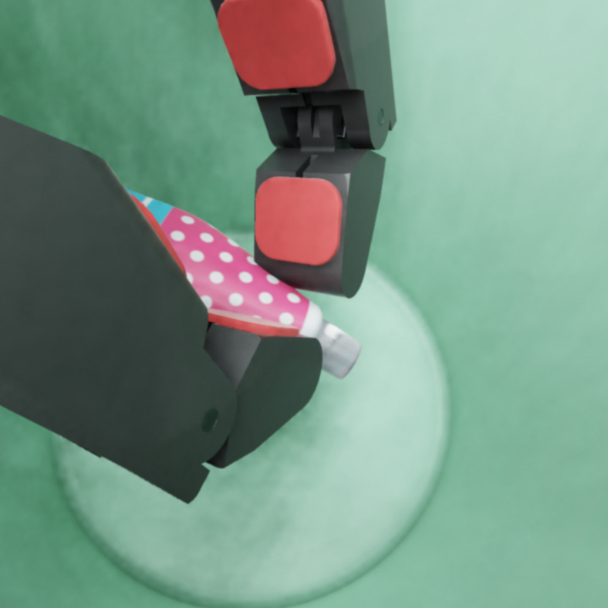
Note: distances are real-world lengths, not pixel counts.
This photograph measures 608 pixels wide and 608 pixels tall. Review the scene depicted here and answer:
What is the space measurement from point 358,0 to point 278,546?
223 millimetres

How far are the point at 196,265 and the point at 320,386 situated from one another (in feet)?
0.41

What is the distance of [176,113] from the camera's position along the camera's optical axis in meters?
0.23

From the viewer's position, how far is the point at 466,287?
23.6 cm

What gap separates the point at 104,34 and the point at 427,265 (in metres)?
0.20

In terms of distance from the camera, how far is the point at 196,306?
89 millimetres

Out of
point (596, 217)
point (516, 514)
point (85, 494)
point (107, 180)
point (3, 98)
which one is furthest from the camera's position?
point (85, 494)

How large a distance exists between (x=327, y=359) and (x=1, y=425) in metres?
0.15

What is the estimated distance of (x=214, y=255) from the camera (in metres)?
0.17

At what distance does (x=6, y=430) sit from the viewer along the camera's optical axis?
0.631 ft

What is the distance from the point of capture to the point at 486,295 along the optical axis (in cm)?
22.0

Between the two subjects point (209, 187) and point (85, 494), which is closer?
point (85, 494)

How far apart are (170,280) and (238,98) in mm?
188

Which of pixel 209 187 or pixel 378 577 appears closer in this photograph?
pixel 378 577

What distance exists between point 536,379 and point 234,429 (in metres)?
0.12

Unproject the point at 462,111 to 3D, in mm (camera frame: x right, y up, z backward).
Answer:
(68, 83, -200)

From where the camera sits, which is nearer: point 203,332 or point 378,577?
point 203,332

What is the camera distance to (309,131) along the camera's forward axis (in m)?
0.16

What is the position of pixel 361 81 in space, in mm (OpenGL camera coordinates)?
(17, 68, -140)

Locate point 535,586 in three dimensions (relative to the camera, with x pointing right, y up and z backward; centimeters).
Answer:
(5.0, -6.1, -9.6)

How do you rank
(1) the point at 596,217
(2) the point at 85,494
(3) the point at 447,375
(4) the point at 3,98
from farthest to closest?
(3) the point at 447,375 → (2) the point at 85,494 → (4) the point at 3,98 → (1) the point at 596,217

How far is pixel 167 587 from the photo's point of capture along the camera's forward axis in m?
0.20

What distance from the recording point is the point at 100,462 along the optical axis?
0.748 feet
